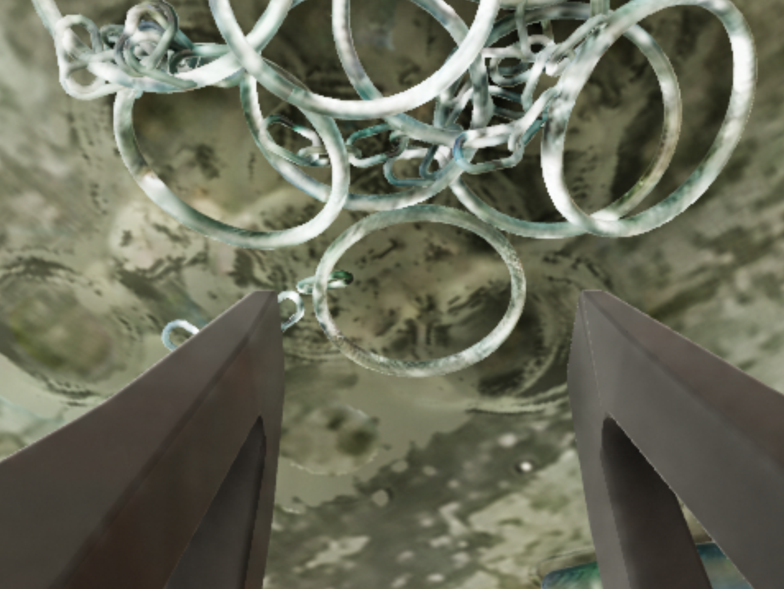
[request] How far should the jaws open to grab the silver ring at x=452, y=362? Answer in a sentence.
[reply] The estimated width of the silver ring at x=452, y=362 is 0.027 meters.
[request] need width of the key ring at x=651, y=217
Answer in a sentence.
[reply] The key ring at x=651, y=217 is roughly 0.026 meters across.
